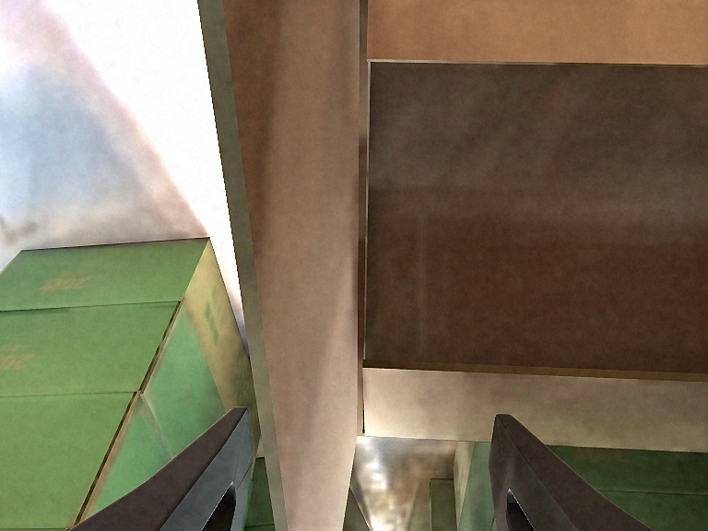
1. Estimate how far the surface at x=64, y=357 lies from the surface at x=244, y=370 in the physical scene. (Unit: metres)
0.206m
2. How far away from the viewer does the surface at x=661, y=147 sit? (Unit: metres)
0.167m
3. If I'm looking through this camera, how far away is the surface at x=359, y=348? (Unit: metres)
0.195m
4. How much distance separates the camera from the surface at x=477, y=201? (Unit: metres)
0.181m
5. From this vantage point, how far off is the surface at x=304, y=383? (Unit: metres)
0.099m
6. How much farther away does the surface at x=244, y=370 sit than the surface at x=434, y=339? (Unit: metres)
0.350m
